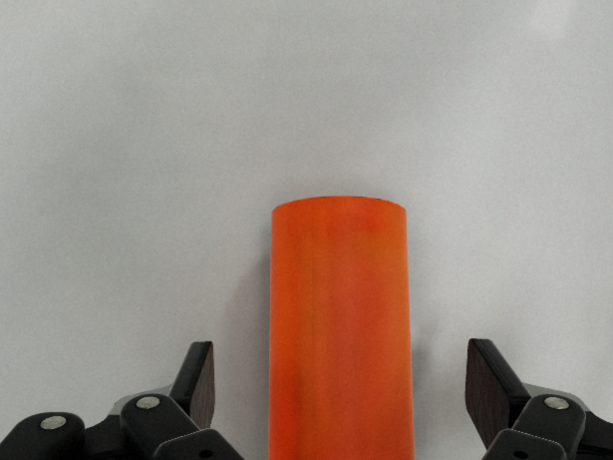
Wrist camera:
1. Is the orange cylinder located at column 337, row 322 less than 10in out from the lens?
yes
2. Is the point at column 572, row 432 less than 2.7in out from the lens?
no
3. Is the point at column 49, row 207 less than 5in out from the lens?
no
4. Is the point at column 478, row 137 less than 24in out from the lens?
yes
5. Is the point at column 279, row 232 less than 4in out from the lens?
no
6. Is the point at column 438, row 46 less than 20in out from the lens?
yes
